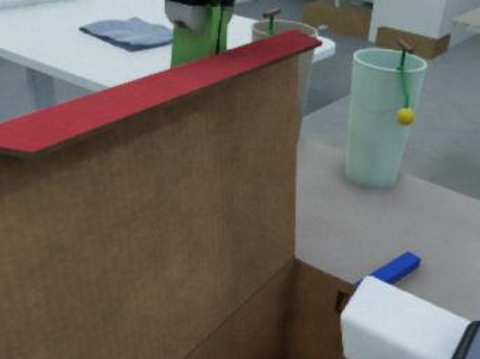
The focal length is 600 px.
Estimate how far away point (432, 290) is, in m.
0.583
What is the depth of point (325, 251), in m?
0.622
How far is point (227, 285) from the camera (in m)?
0.357
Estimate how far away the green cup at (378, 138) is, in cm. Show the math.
Physical span ≈ 17.3 cm
Edges: (375, 188), (384, 49)
Span in the image = sqrt((384 - 375)^2 + (188 - 49)^2) = 139 px
Distance = focal length * physical span / span in the image = 600 * 17.3 / 139 = 74.7 cm
